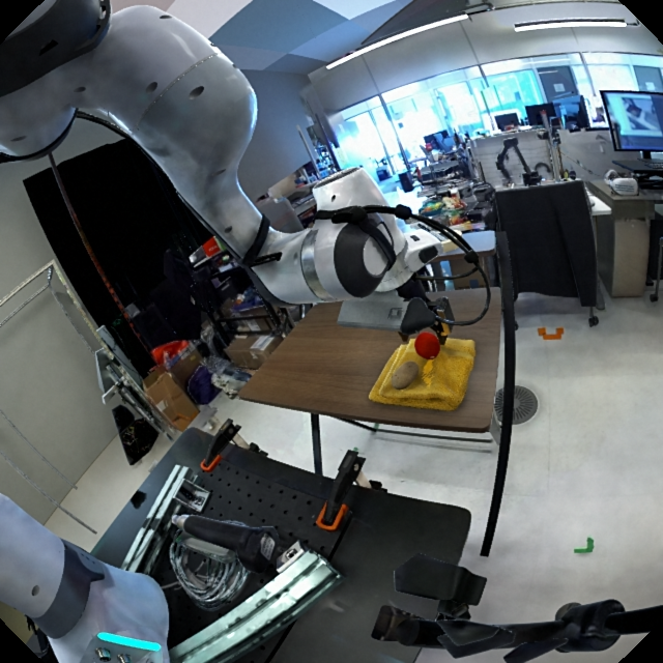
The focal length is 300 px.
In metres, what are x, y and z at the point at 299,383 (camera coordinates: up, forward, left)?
(-0.126, 0.718, 0.076)

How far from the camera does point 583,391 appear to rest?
3.324ft

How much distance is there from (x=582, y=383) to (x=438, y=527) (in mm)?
1294

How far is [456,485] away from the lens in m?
0.989

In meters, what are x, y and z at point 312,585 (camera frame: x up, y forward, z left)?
(-0.252, 0.224, 0.019)

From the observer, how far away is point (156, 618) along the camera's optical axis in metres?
0.186

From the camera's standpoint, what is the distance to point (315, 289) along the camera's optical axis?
34.2 cm

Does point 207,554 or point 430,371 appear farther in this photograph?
point 430,371

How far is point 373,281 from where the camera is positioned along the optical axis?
32.7 centimetres

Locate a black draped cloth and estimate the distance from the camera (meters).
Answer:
[570, 266], 1.163 meters

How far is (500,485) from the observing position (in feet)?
2.259

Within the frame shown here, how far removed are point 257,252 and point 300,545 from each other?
1.143 ft

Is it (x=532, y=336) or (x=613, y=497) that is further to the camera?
(x=532, y=336)

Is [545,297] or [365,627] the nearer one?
[365,627]

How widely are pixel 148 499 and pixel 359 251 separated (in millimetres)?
589

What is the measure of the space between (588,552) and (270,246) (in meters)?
1.231

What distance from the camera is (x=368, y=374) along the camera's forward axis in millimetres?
649

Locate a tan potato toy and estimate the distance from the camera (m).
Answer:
(399, 377), 0.522 m

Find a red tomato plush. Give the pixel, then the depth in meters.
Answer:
(425, 348), 0.550 meters

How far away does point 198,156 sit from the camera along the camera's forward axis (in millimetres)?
199
